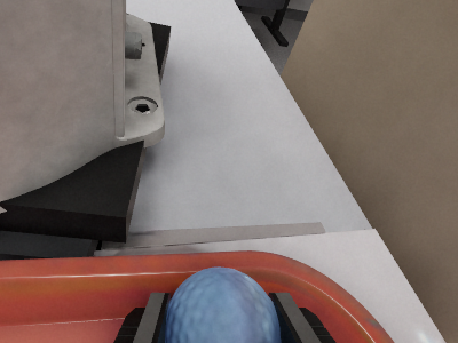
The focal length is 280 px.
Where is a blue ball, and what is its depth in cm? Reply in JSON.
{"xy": [241, 325], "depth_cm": 8.0}
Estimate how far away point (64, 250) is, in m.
0.118
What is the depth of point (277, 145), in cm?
22.4
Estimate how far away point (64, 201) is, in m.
0.110
